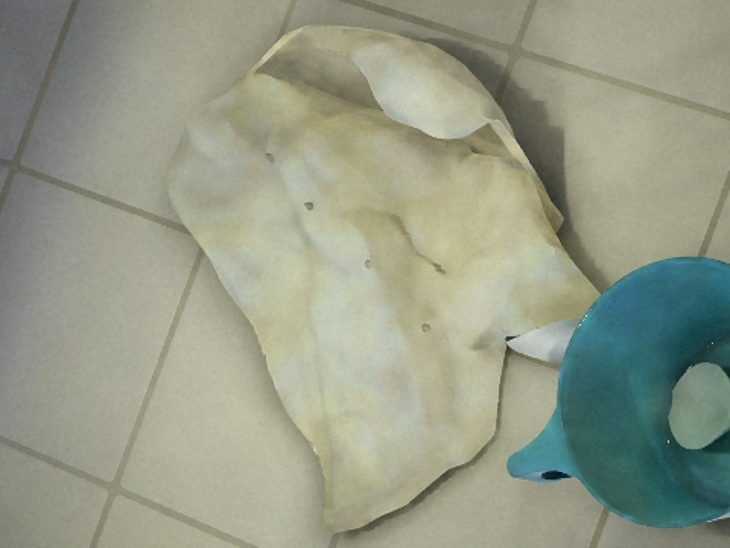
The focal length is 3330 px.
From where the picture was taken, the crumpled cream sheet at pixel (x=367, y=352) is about one hundred thirty centimetres away.
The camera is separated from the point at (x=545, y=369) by one hundred twenty-eight centimetres.
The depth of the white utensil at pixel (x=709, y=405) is one hundred twenty-three centimetres.
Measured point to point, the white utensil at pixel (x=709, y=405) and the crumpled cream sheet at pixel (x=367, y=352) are fifteen centimetres apart.
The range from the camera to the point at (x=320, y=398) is one hundred thirty-two centimetres.
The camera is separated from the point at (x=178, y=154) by one hundred thirty-six centimetres.
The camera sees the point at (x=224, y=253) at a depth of one hundred thirty-five centimetres.
